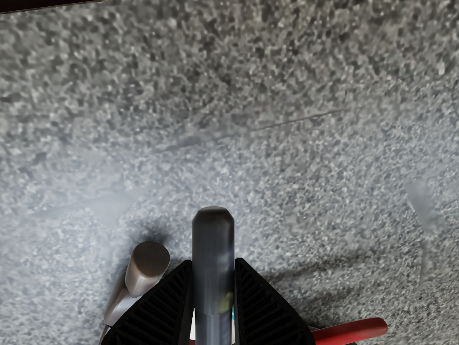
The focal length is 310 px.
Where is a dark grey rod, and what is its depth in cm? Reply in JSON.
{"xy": [205, 252], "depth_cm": 12.5}
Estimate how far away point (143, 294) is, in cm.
19.8
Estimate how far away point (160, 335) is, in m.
0.105
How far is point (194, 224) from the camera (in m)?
0.126
